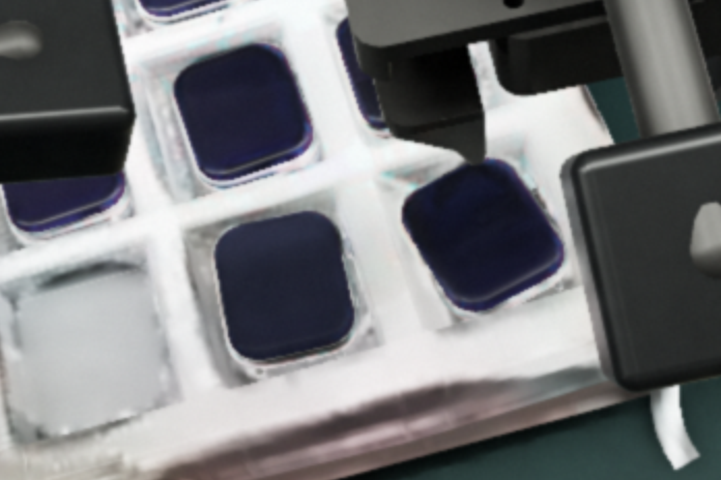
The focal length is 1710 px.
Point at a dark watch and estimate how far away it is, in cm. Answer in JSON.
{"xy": [284, 263], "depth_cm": 48.2}
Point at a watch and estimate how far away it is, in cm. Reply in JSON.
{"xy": [270, 116], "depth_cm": 50.4}
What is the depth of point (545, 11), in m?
0.321
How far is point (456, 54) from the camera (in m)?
0.353
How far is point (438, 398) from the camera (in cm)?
46.7
